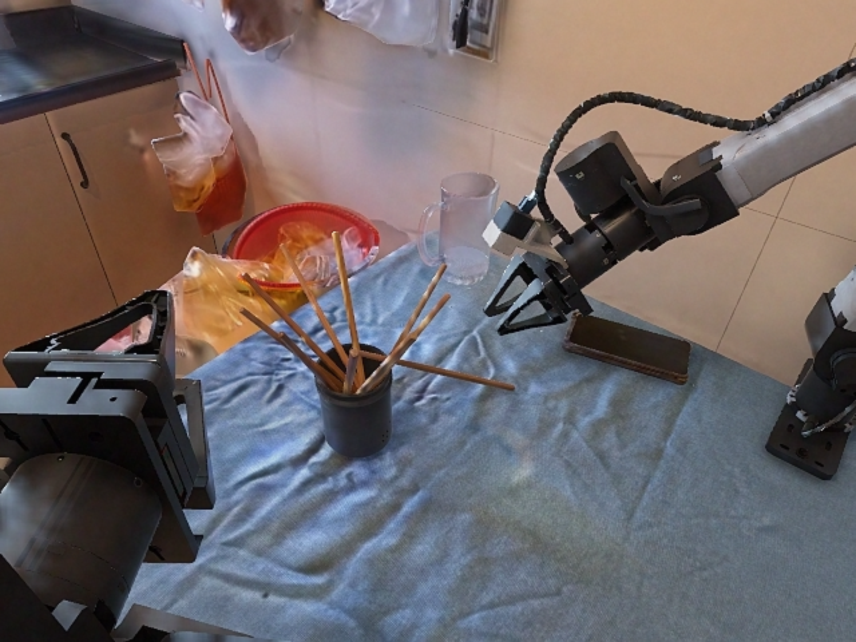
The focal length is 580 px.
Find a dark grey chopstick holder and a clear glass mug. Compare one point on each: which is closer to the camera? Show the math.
Dark grey chopstick holder: at (360, 421), depth ≈ 60.0 cm
Clear glass mug: at (464, 252), depth ≈ 86.3 cm
Compare the depths: 60.0 < 86.3
Answer: dark grey chopstick holder
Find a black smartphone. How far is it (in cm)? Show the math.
Location: (644, 355)
Edge pixels: (568, 329), (688, 364)
Span in the image = √((688 − 568)² + (364 − 329)²) = 125 px
Real span ≈ 15.9 cm
Depth = focal length × real span ÷ span in the image = 580 × 15.9 ÷ 125 = 73.8 cm
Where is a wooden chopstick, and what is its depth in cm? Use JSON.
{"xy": [456, 376], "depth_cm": 66.5}
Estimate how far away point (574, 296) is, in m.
0.617
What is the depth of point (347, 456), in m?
0.637
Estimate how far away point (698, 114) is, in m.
0.551
